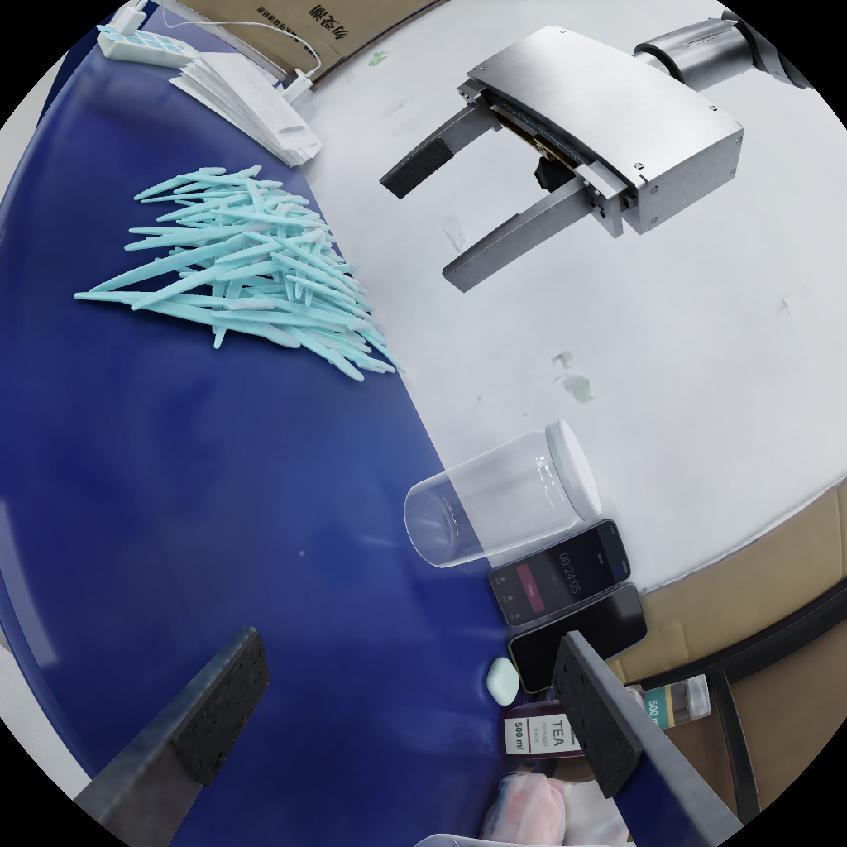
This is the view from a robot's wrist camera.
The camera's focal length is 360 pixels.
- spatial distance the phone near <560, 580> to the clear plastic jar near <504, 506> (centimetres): 16.9
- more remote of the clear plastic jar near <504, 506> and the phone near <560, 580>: phone
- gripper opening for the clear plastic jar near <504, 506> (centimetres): 7.9
